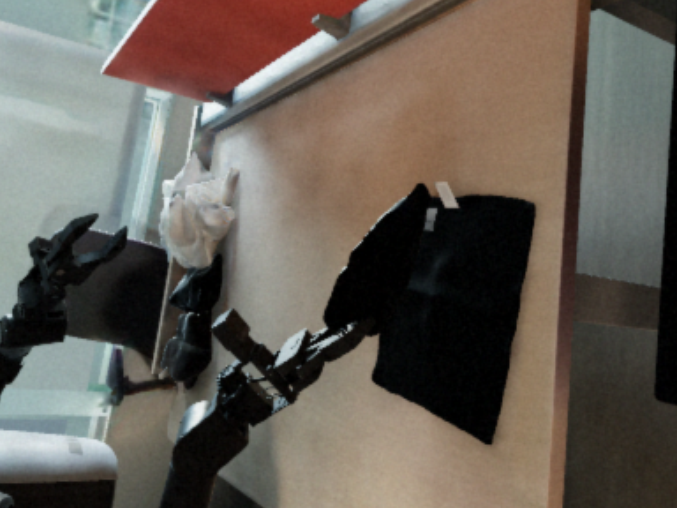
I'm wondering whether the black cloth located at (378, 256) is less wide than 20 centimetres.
Yep

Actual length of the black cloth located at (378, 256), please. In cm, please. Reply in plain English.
23.4 centimetres, roughly.

